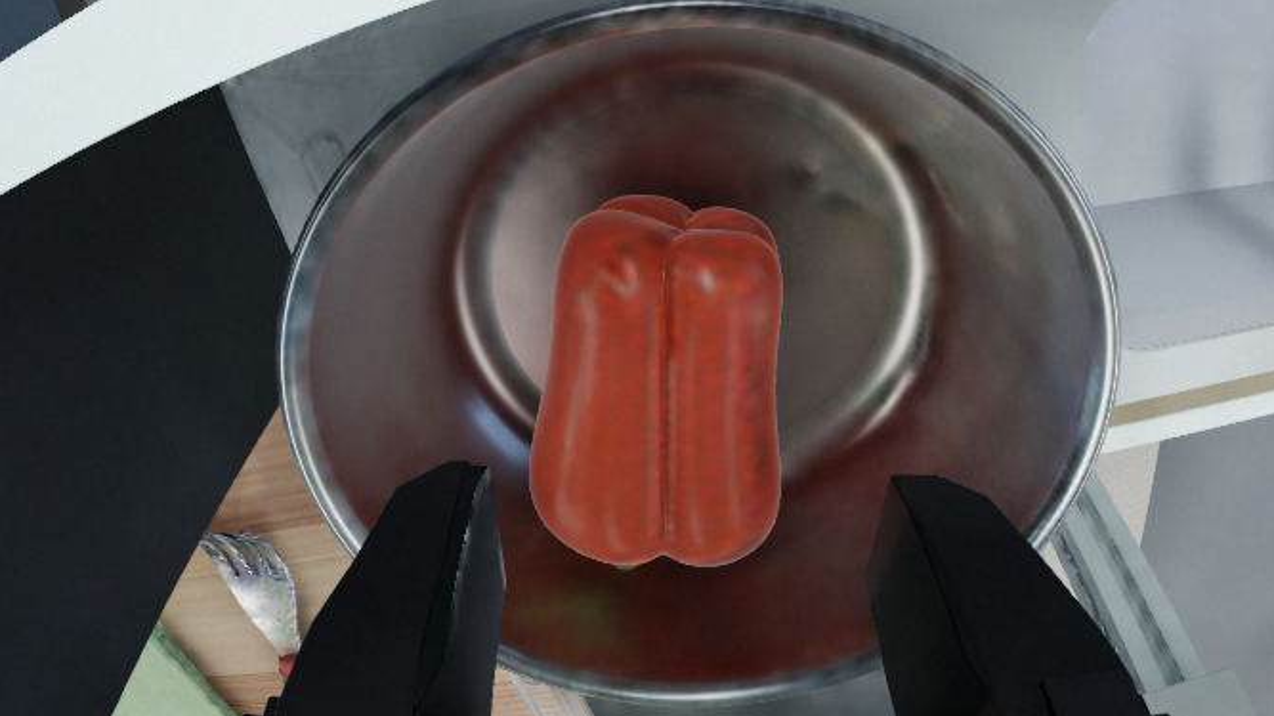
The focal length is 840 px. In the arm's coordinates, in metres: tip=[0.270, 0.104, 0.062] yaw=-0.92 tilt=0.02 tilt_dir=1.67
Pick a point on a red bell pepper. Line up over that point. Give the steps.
Red bell pepper: pixel (659, 405)
Where the gripper would land: (690, 451)
Gap right in the picture ≈ -0.004 m
Gap up in the picture ≈ 0.006 m
Picture right, in the arm's axes = (cos(yaw), sin(yaw)) = (cos(-0.92), sin(-0.92)) = (0.606, -0.796)
Picture up, in the arm's axes = (-sin(yaw), cos(yaw)) = (0.796, 0.606)
Move = gap right × picture right + gap up × picture up = -0.004 × (0.606, -0.796) + 0.006 × (0.796, 0.606) = (0.002, 0.007) m
Goal = tip + move = (0.270, 0.104) + (0.002, 0.007) = (0.272, 0.111) m
Length of the move = √(0.002² + 0.007²) = 0.007 m
Already lined up (within 0.02 m)? 0.007 < 0.02, so yes
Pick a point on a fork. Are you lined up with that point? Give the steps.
Fork: pixel (256, 596)
Where the gripper would land: (690, 451)
Gap right in the picture ≈ -0.123 m
Gap up in the picture ≈ -0.101 m
Picture right, in the arm's axes = (cos(yaw), sin(yaw)) = (cos(-0.92), sin(-0.92)) = (0.606, -0.796)
Picture up, in the arm's axes = (-sin(yaw), cos(yaw)) = (0.796, 0.606)
Move = gap right × picture right + gap up × picture up = -0.123 × (0.606, -0.796) + (-0.101) × (0.796, 0.606) = (-0.155, 0.037) m
Goal = tip + move = (0.270, 0.104) + (-0.155, 0.037) = (0.115, 0.141) m
Length of the move = √((-0.155)² + 0.037²) = 0.159 m
Lined up (within 0.02 m)? 0.159 ≥ 0.02, so no
